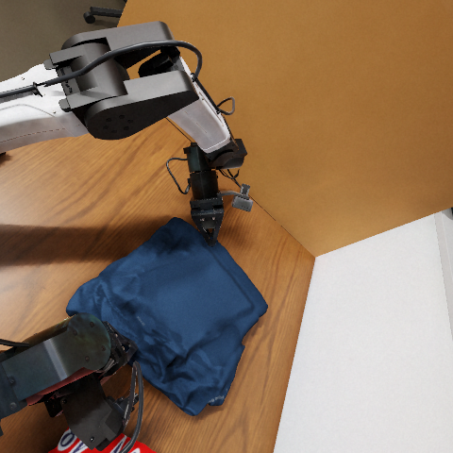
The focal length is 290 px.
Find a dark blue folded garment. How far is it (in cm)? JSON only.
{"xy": [171, 330], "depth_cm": 49.3}
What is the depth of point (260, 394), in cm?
65.0
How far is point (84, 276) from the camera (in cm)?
51.3
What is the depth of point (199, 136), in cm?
46.7
